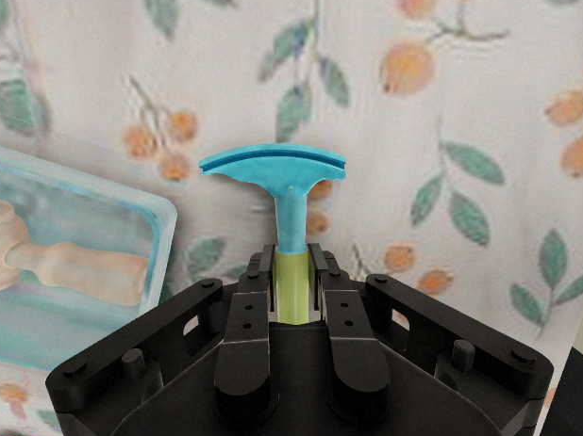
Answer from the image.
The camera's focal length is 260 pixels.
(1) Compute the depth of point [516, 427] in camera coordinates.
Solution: 6.6cm
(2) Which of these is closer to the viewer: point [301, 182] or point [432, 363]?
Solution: point [432, 363]
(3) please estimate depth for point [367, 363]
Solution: 5.9cm
